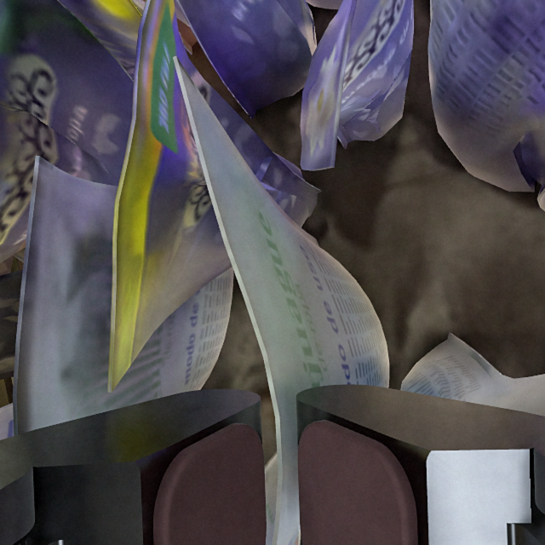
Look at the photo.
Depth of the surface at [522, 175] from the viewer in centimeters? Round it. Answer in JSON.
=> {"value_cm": 25}
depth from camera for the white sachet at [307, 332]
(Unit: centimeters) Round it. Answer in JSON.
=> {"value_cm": 16}
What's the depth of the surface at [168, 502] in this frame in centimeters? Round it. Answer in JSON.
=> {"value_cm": 8}
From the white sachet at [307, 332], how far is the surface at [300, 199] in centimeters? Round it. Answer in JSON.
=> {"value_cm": 11}
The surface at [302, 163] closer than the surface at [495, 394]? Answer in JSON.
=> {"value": true}
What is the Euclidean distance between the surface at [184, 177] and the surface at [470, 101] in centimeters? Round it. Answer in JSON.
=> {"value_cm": 11}
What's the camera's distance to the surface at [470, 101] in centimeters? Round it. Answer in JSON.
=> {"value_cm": 21}
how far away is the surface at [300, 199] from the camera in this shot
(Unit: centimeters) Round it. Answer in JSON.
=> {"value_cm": 26}
